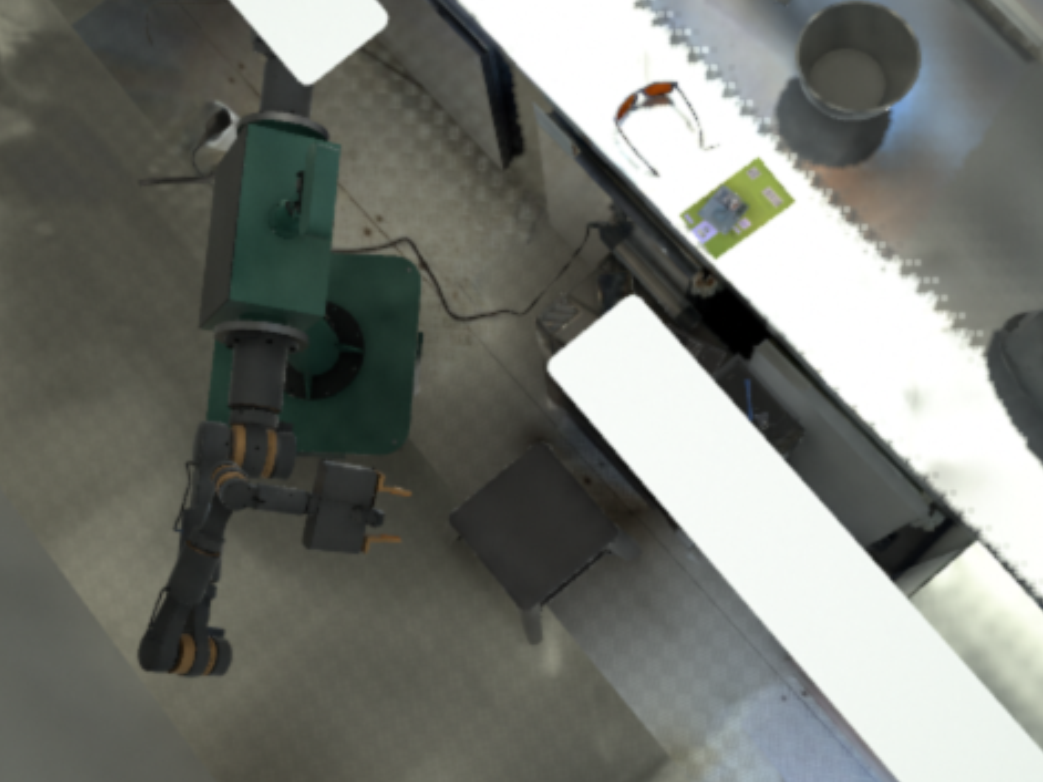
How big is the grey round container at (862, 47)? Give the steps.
True span ~ 22.7 cm
Edge pixels: (794, 59), (921, 59)
Span in the image = 921 - 794 = 127 px
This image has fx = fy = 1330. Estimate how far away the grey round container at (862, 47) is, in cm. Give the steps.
Depth = focal length * true span / span in the image = 1330 * 22.7 / 127 = 237.7 cm
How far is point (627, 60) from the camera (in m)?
2.574
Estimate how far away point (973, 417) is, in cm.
238.7
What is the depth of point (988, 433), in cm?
238.0
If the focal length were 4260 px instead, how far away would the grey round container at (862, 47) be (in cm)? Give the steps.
Depth = focal length * true span / span in the image = 4260 * 22.7 / 127 = 761.4 cm
